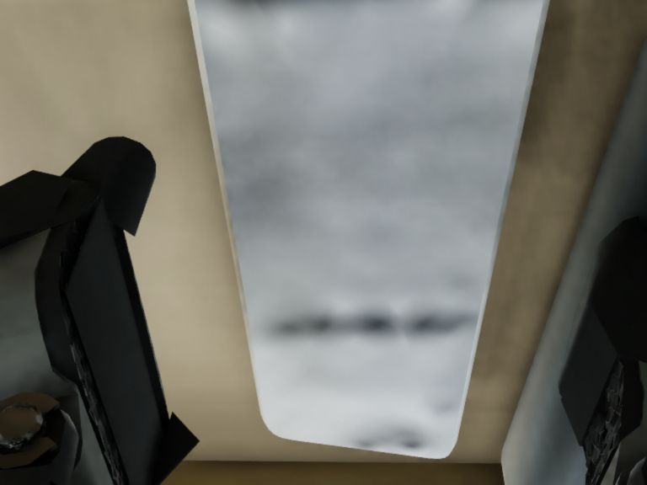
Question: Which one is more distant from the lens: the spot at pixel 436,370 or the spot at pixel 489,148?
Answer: spot at pixel 436,370

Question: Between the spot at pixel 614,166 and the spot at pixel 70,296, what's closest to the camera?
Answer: spot at pixel 70,296

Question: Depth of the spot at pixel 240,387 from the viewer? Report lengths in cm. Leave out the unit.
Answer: 19.6

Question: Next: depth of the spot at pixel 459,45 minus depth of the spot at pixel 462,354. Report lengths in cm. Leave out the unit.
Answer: -4.5

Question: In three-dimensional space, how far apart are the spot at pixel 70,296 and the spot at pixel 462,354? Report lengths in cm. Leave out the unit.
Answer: 8.6

